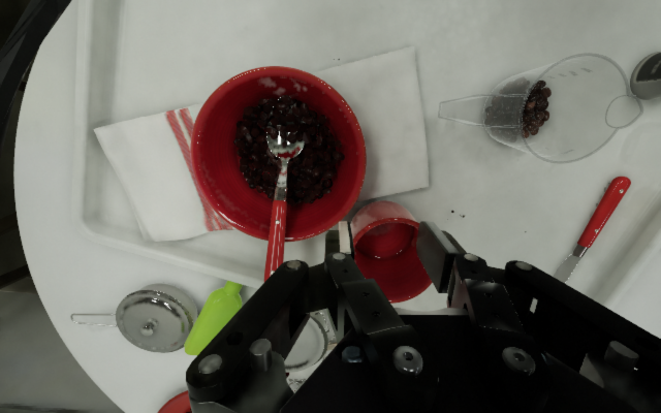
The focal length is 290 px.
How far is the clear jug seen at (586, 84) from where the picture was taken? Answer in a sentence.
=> It's roughly 253mm from the lens.
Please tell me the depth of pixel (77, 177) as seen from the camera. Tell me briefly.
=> Maybe 320mm.
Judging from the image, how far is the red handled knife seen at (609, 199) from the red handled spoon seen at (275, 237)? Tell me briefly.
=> Looks like 368mm.
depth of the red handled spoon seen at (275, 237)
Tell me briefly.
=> 288mm from the camera.
